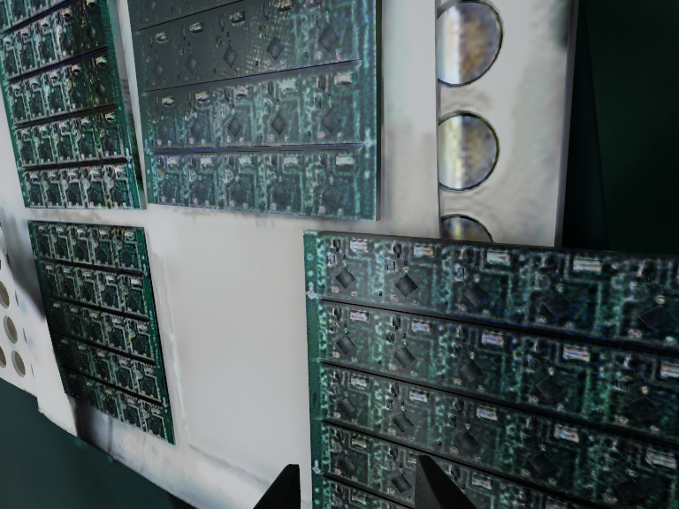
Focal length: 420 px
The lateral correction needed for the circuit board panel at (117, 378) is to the left.
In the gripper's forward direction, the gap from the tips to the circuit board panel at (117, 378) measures 119 millimetres.
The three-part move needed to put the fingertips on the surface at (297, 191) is 20 millimetres to the left, 64 millimetres up and 57 millimetres forward.
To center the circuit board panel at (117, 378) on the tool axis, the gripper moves 133 millimetres to the left and 50 millimetres down.
